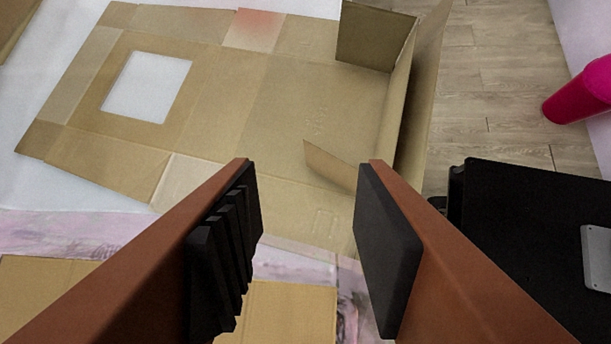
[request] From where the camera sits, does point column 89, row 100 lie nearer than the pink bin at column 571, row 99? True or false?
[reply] true
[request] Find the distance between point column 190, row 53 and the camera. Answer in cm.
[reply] 30.2
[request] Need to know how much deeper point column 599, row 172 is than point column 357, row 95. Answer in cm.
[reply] 67.2
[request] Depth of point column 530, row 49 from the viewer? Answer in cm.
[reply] 114.8
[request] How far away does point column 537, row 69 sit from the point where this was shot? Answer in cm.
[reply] 110.9
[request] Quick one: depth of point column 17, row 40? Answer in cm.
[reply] 34.9
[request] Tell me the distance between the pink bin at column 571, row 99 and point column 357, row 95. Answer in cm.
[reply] 134.3
